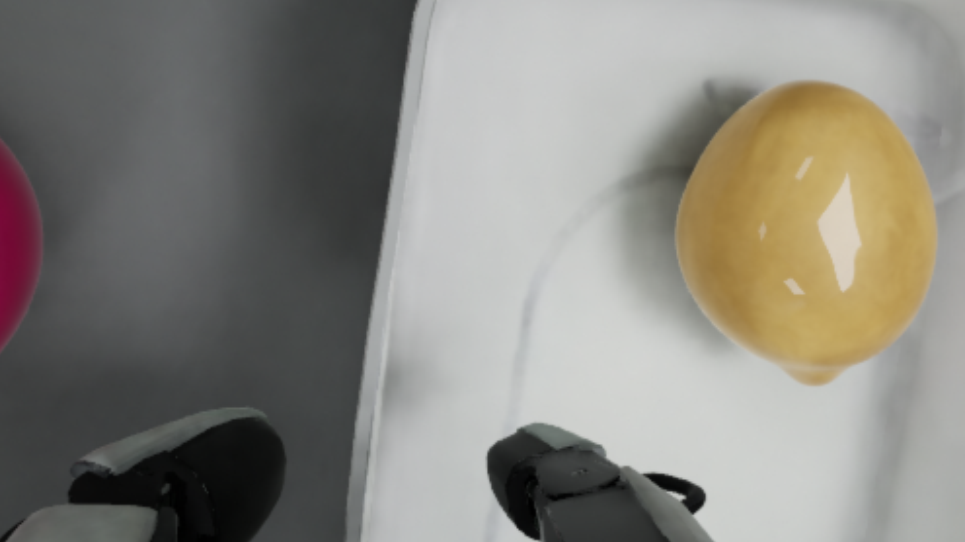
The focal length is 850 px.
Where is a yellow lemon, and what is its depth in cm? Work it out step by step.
Position in the image: (811, 184)
Opposite edges: (715, 134), (908, 327)
Size in the image = √((908 - 715)² + (327 - 134)²) = 273 px
True size ≈ 7.0 cm
Distance from the camera = focal length · true size / size in the image = 850 · 7.0 / 273 = 21.8 cm
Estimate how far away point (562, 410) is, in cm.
27.1
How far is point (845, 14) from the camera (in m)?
0.265
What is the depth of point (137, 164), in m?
0.237
